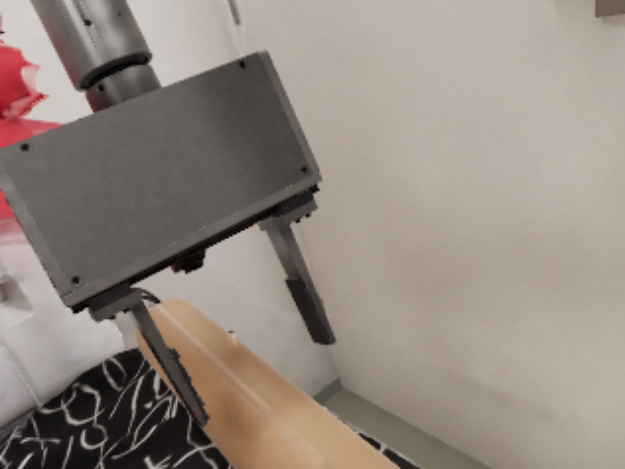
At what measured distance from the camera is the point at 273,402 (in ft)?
1.12

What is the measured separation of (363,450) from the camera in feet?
0.97

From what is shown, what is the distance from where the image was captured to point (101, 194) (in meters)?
0.28

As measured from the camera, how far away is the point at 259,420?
331mm
